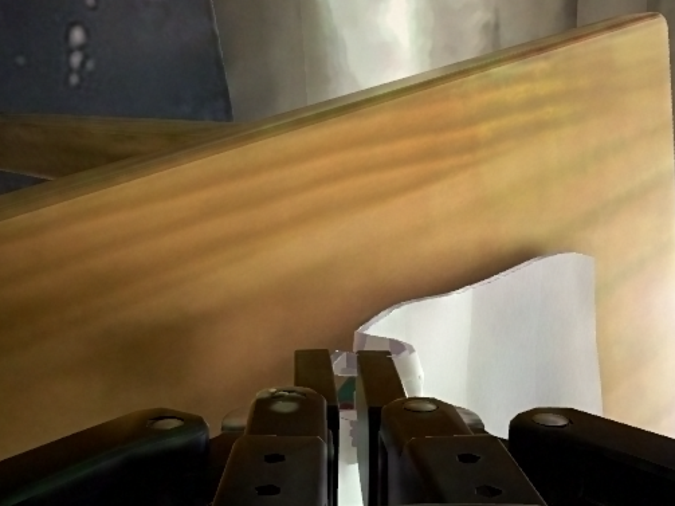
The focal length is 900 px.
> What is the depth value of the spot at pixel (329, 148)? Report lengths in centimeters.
About 20.7 centimeters
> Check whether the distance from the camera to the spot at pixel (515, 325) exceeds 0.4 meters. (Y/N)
N
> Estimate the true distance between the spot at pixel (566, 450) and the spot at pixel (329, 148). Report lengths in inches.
About 4.1 inches
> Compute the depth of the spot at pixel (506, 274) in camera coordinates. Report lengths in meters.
About 0.244 meters
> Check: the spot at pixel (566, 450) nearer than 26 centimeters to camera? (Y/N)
Y
